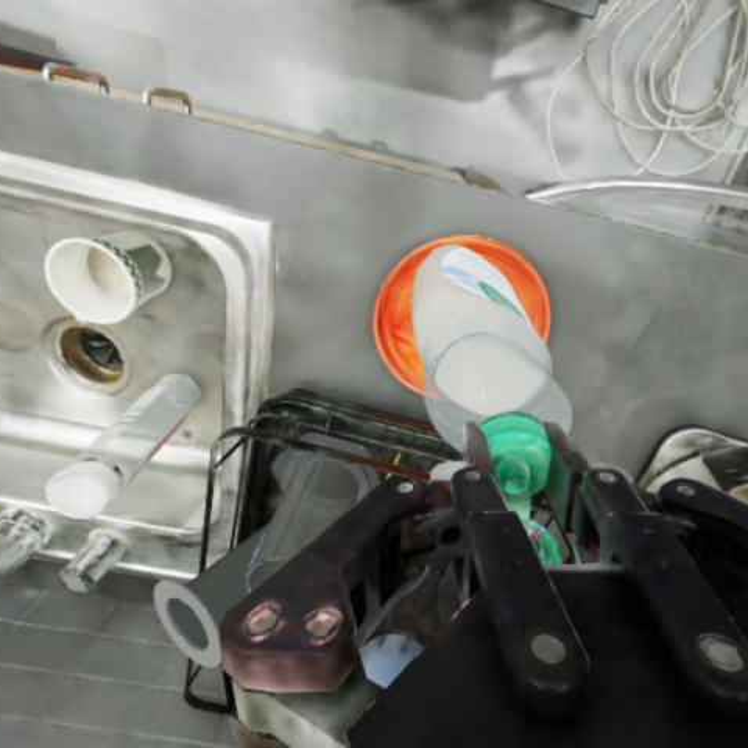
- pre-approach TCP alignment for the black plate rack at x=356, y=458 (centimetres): 8.4 to the left; 8.5 down
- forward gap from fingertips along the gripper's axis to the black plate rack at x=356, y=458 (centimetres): 14.7
